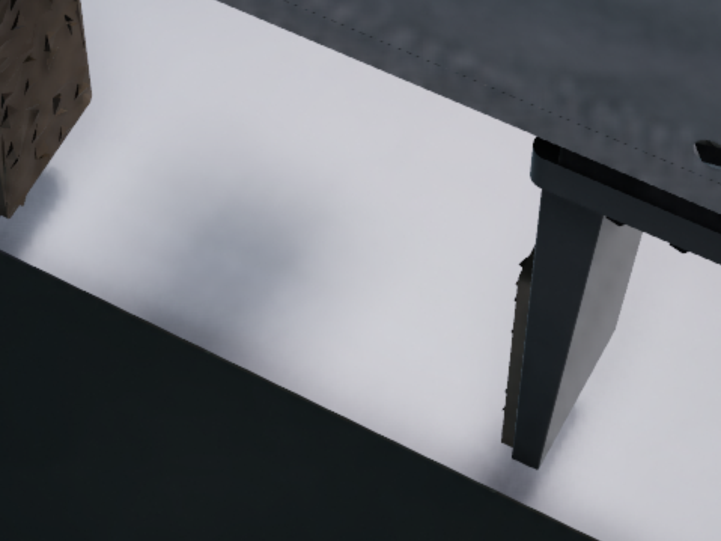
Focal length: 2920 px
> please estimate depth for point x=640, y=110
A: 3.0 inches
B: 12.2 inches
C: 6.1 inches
B
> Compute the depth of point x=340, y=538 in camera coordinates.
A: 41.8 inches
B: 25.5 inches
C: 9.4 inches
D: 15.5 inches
D
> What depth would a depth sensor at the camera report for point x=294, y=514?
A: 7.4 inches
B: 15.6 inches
B
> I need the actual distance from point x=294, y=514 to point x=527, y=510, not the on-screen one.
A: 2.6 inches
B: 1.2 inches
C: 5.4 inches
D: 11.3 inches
B
